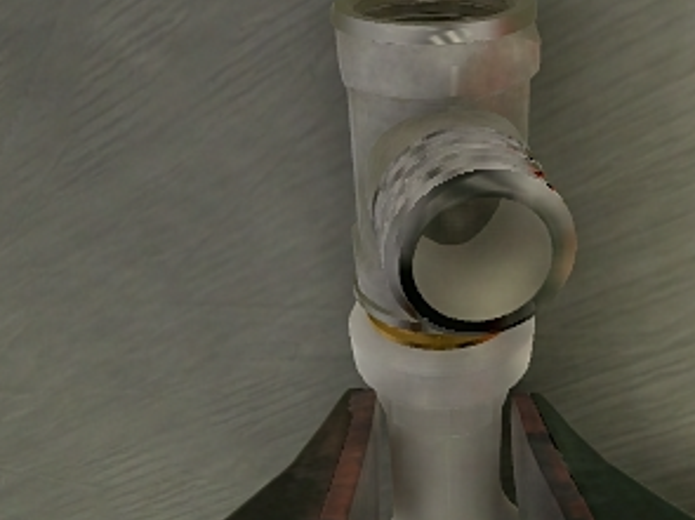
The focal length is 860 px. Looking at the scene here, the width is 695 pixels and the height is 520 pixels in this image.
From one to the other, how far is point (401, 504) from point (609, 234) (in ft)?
0.18

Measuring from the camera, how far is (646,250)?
5.26 inches

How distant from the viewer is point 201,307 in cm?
17.1

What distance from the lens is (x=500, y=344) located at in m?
0.12

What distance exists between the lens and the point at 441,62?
0.10 m

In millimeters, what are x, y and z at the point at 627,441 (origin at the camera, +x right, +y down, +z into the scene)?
(50, 32, 149)

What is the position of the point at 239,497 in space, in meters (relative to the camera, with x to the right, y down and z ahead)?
(-0.023, 0.051, 0.189)

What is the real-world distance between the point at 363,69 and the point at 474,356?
0.04m

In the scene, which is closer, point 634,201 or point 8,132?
point 634,201

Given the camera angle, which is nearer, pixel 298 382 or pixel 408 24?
pixel 408 24

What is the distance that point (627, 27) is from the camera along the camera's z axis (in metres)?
0.12

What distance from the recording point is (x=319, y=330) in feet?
0.54

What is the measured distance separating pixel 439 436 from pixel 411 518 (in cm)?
2.1

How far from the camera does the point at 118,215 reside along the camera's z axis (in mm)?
169

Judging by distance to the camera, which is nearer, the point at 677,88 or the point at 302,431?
the point at 677,88

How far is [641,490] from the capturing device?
9.7 cm

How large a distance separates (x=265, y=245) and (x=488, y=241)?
6.3 centimetres
